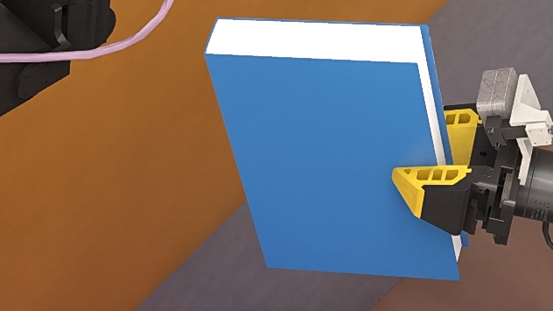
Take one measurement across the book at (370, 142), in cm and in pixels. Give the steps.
Actual size ≈ 17.0 cm
Endpoints: (238, 167), (447, 128)
Apparent size = sqrt((447 - 238)^2 + (167 - 128)^2) = 213 px
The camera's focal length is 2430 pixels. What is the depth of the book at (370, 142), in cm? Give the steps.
Depth = focal length * actual size / apparent size = 2430 * 17.0 / 213 = 193.9 cm
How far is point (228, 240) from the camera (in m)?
2.993
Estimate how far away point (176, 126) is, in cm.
274.3
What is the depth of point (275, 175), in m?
1.949
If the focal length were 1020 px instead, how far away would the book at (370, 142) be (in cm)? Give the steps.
Depth = focal length * actual size / apparent size = 1020 * 17.0 / 213 = 81.4 cm
